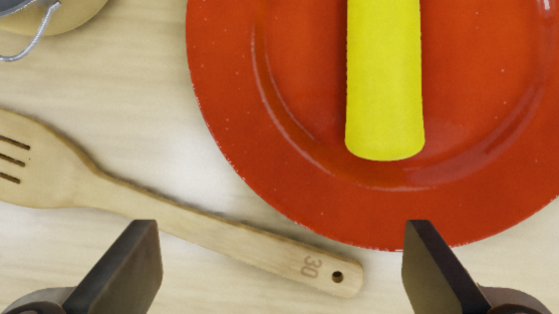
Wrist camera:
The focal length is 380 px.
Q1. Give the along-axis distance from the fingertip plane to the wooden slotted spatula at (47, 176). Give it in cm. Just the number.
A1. 12.6

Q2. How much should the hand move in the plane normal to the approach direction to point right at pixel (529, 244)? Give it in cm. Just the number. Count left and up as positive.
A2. -15.5, -6.9

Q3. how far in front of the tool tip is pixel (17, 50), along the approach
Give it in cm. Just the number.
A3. 15.4

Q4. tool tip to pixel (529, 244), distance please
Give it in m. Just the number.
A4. 0.203

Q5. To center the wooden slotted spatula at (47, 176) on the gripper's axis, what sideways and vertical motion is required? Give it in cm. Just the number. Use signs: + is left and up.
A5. +15.8, -2.9

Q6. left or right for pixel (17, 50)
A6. left

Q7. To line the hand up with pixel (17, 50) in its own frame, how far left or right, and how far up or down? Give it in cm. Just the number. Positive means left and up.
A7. +18.0, +5.0

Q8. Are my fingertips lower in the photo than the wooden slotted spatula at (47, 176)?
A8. yes

